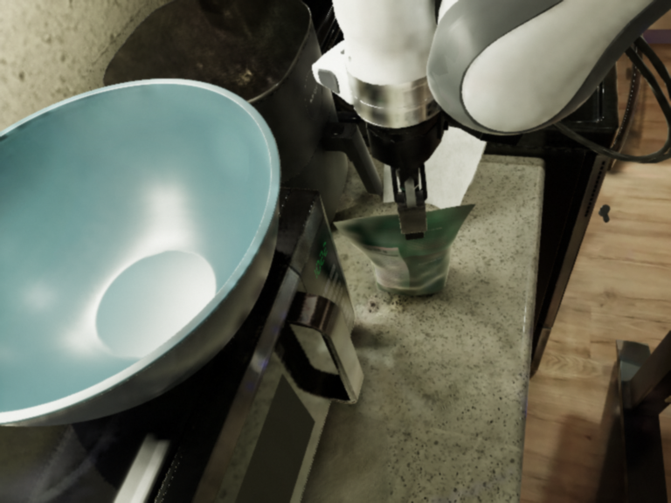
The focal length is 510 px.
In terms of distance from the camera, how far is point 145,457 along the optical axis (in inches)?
14.55

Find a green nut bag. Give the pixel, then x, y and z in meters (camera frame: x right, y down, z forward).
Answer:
(423, 261), at (0.113, 0.013, 0.651)

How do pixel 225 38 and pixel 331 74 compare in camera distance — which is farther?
pixel 225 38

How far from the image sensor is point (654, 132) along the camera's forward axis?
1.954m

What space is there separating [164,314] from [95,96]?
7.81 inches

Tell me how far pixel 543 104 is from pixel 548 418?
133.7 centimetres

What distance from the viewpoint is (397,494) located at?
0.580 m

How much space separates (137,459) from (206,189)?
234 mm

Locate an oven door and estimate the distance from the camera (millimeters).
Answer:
[586,197], 887 millimeters

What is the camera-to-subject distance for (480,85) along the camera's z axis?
293mm

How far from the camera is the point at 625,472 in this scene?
120.3 centimetres

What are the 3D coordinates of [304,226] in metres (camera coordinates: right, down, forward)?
(-0.029, -0.023, 0.473)

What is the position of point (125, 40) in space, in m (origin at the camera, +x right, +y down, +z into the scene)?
(-0.303, -0.304, 0.729)

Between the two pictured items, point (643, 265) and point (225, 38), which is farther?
point (643, 265)

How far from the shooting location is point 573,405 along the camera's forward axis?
142.5cm

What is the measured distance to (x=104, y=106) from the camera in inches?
17.54

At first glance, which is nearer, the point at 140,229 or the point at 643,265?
the point at 140,229

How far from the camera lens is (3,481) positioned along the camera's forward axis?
378mm

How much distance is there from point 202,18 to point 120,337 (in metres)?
0.483
